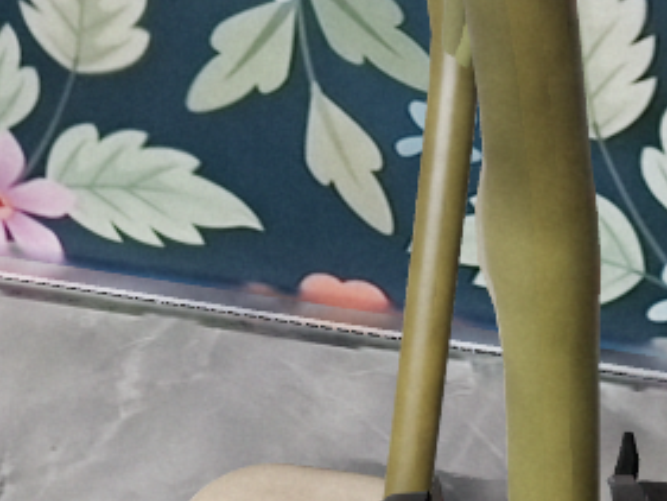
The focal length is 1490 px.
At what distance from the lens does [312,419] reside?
472 mm

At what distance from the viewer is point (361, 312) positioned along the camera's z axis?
1.759 feet

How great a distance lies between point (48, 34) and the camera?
0.51 meters

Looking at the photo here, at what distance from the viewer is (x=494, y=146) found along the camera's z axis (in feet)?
0.19

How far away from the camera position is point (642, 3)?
0.43 meters

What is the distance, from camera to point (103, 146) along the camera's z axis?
0.53m

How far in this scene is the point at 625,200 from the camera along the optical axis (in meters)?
0.47

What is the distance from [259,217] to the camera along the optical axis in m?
0.53

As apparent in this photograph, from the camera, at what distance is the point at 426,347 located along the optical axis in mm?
118
